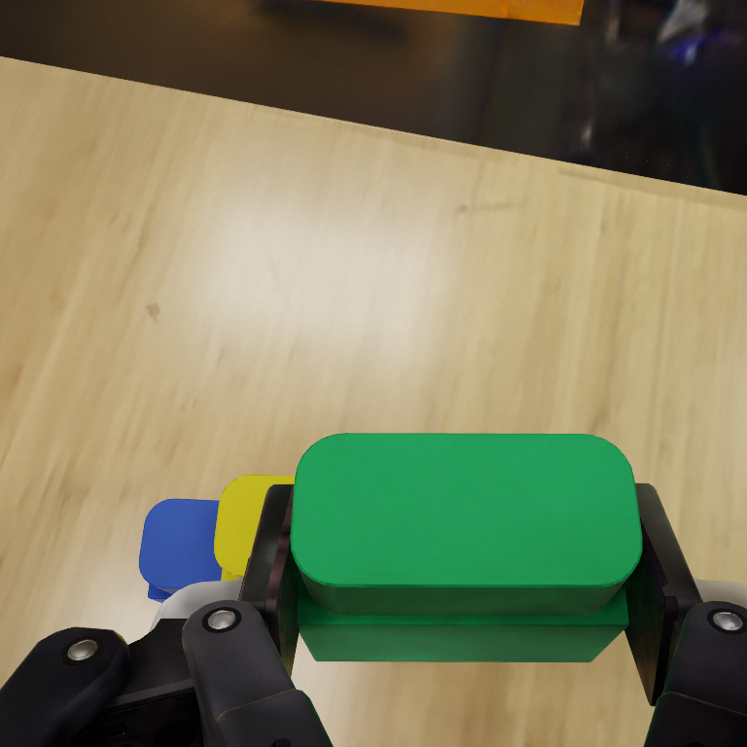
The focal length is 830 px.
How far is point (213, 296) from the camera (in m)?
0.399
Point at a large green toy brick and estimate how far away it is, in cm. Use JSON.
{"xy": [553, 535], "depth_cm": 14.1}
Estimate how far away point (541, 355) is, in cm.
39.2
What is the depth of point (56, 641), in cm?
12.0
